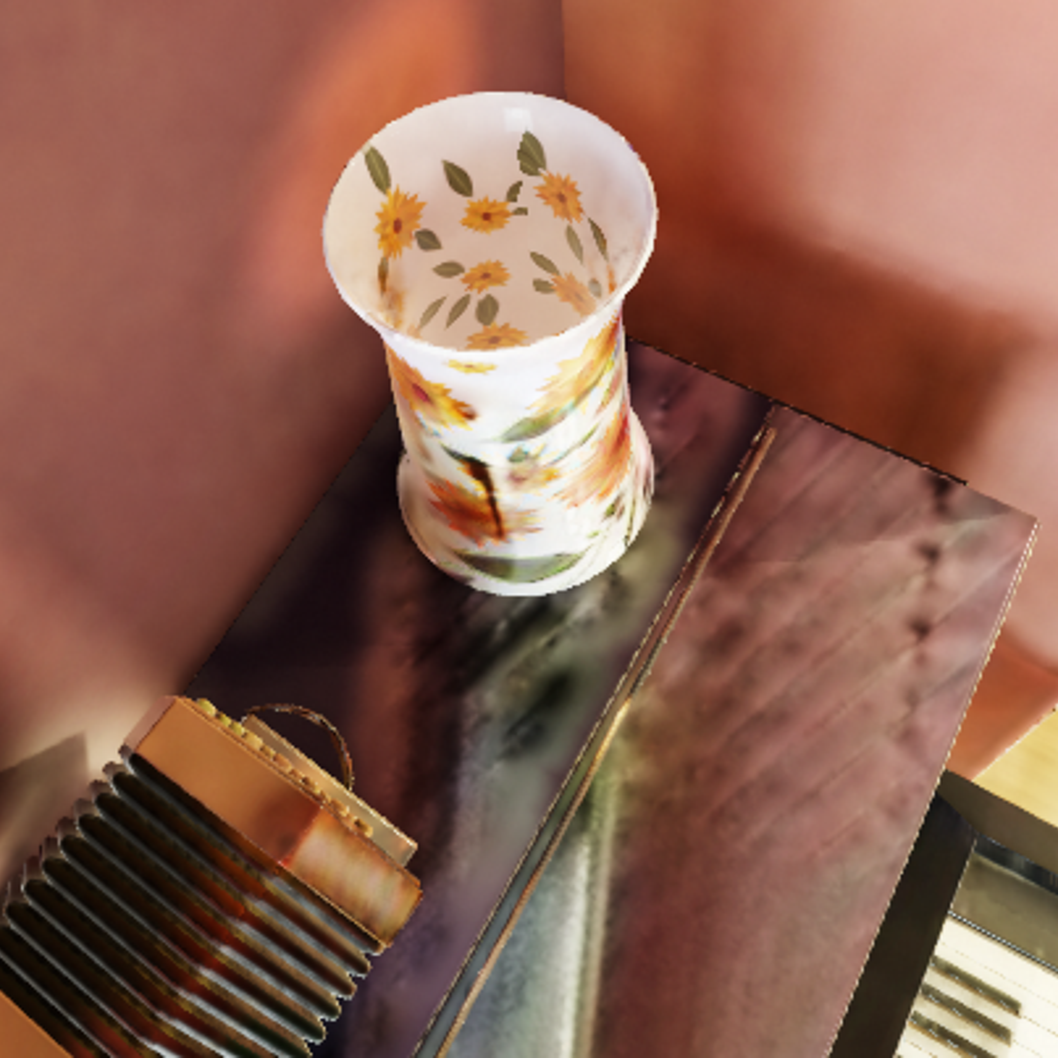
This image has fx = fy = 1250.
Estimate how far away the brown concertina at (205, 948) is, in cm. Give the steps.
True span ~ 16.3 cm
Endpoints: (55, 824), (318, 1041)
Span in pixels = sqrt((318 - 55)**2 + (1041 - 824)**2) = 341 px
Depth = focal length * true span / span in pixels = 1250 * 16.3 / 341 = 59.8 cm
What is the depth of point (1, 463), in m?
0.54
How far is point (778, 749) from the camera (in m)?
0.73
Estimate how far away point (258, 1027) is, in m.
0.57
